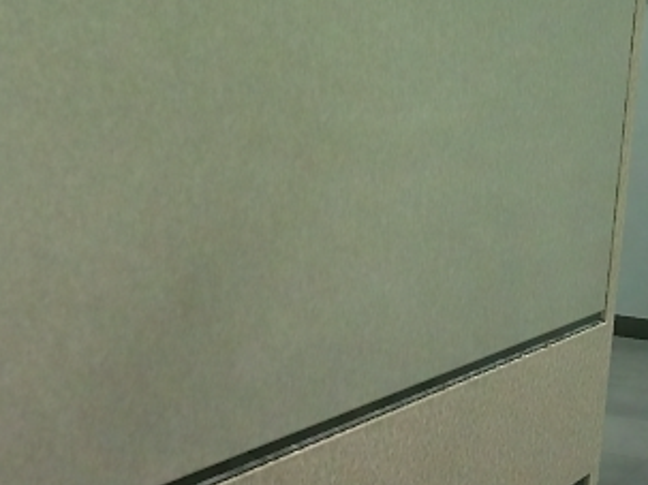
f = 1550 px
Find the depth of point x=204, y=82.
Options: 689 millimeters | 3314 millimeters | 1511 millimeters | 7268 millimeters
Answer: 689 millimeters
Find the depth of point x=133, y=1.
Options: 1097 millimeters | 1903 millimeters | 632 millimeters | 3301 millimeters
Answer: 632 millimeters
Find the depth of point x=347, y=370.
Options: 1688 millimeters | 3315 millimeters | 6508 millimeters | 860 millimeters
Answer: 860 millimeters
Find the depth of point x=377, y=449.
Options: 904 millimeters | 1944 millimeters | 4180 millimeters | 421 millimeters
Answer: 904 millimeters
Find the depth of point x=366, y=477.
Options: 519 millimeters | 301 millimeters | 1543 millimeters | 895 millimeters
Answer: 895 millimeters
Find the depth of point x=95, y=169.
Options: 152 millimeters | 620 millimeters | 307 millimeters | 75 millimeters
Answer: 620 millimeters
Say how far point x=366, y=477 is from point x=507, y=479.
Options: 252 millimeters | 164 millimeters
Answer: 252 millimeters
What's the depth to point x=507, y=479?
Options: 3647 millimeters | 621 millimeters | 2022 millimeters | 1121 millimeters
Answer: 1121 millimeters
